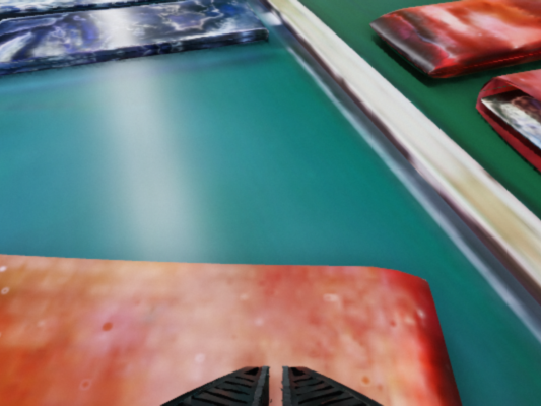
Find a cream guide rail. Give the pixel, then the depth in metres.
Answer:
(515, 248), 0.161 metres

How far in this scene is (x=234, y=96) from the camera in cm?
26.4

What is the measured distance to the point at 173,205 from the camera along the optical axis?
0.641 feet

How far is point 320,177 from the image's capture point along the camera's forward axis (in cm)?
20.6

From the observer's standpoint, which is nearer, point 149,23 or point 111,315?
point 111,315

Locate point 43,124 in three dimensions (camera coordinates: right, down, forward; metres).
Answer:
(-0.128, -0.044, 0.248)

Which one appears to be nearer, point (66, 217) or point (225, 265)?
point (225, 265)

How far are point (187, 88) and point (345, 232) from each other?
0.498 feet

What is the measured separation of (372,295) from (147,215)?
0.349ft

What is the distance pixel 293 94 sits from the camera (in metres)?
0.264

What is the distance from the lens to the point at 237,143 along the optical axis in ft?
0.750

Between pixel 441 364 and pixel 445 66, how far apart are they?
0.662 ft

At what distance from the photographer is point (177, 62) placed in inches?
11.84

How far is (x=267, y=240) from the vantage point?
17.8cm

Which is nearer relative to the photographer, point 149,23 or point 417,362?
point 417,362

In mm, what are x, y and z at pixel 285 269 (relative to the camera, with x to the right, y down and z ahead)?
(5, 22, 142)

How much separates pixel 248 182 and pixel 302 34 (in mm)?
160

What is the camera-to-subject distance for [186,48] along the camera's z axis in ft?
1.017
